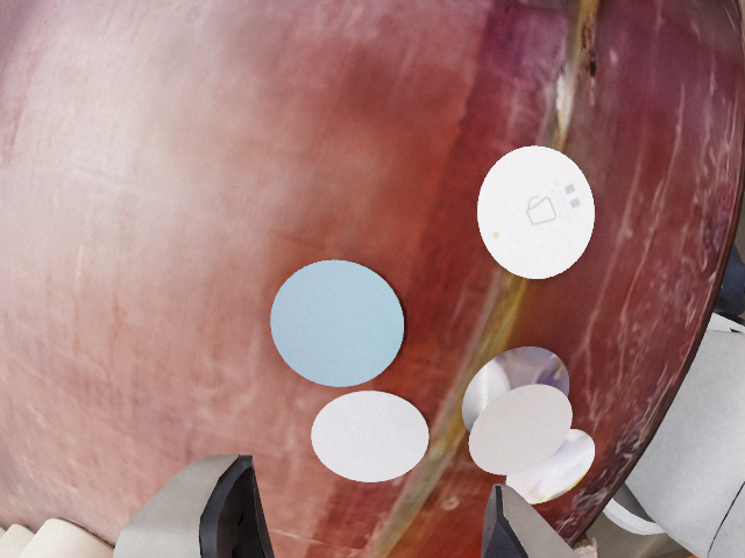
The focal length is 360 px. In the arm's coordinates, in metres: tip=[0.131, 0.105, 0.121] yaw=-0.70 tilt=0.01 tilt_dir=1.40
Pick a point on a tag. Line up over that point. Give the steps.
Tag: at (343, 433)
Where the gripper would land: (378, 393)
Offset right in the picture ≈ -0.015 m
Offset up in the picture ≈ -0.021 m
Picture right, in the arm's axes = (cos(yaw), sin(yaw)) = (cos(-0.70), sin(-0.70)) = (0.765, -0.644)
Picture up, in the arm's axes = (-sin(yaw), cos(yaw)) = (0.644, 0.765)
Move = offset right × picture right + offset up × picture up = -0.015 × (0.765, -0.644) + (-0.021) × (0.644, 0.765) = (-0.025, -0.006) m
Target = tip + move = (0.131, 0.105) + (-0.025, -0.006) = (0.106, 0.099) m
Length of the move = √((-0.025)² + (-0.006)²) = 0.026 m
Lined up to begin with (within 0.02 m)? 0.026 ≥ 0.02, so no
